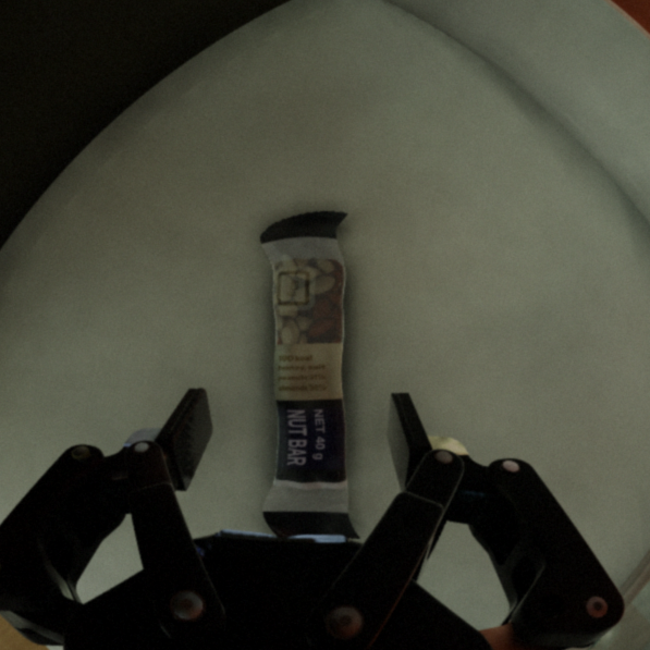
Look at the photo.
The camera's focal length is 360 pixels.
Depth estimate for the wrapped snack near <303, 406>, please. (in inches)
Close to 6.3 inches.
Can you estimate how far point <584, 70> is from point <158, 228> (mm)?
I'd say 286 millimeters.
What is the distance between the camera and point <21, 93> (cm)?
Its depth is about 12.5 centimeters.
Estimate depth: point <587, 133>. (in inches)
Maybe 7.3 inches.
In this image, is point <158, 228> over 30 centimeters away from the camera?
No.
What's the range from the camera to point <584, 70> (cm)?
Somewhere near 14.7 centimeters.
